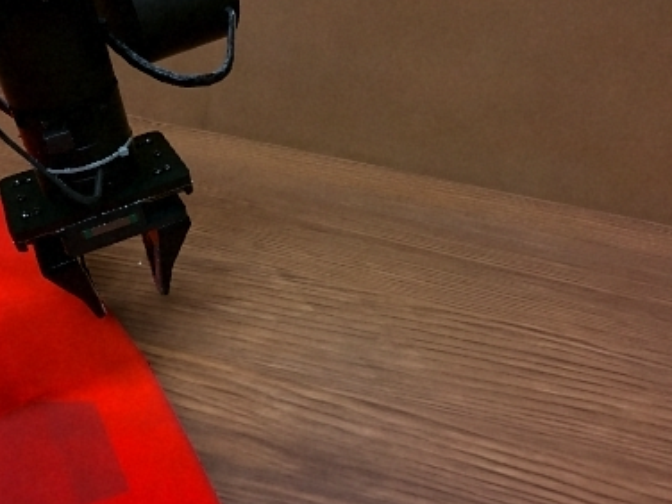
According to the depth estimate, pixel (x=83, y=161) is 31.8 centimetres from the camera.
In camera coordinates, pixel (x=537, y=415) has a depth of 44.0 centimetres.
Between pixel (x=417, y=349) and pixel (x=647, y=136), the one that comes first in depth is pixel (x=417, y=349).
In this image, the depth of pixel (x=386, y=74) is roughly 68.5 centimetres.
